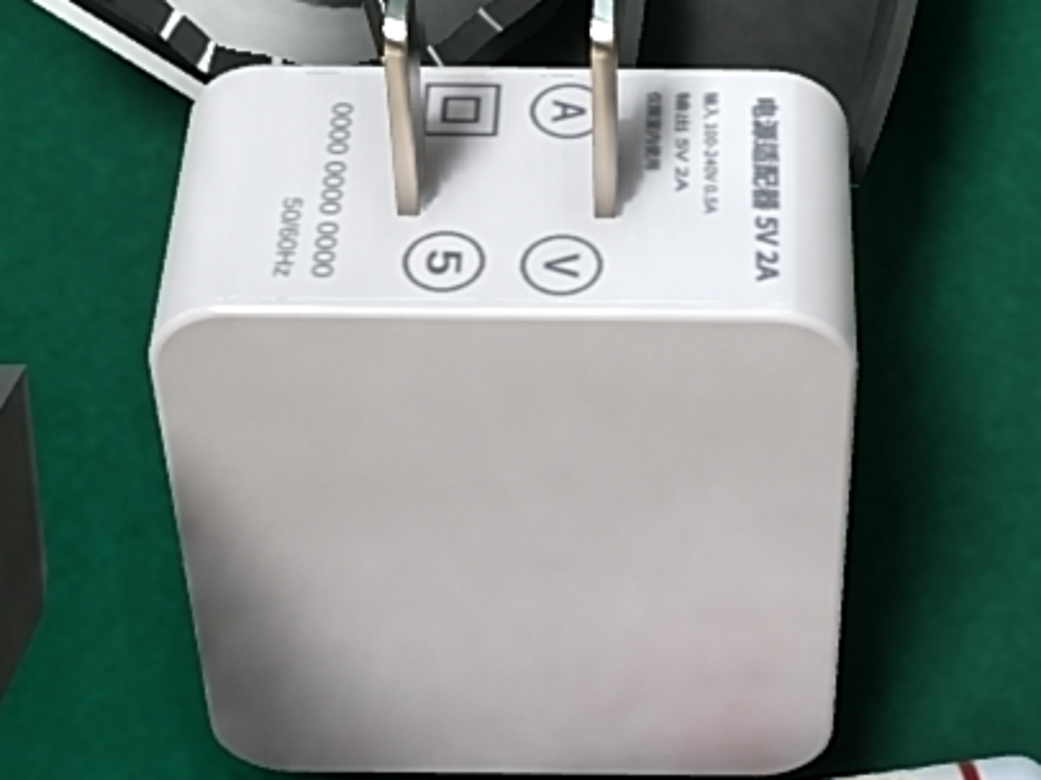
Would the white charger at column 485, row 558 make it through a 9 cm-wide passage? True or false? -> true
Distance of the white charger at column 485, row 558 from the lens? -> about 21 cm
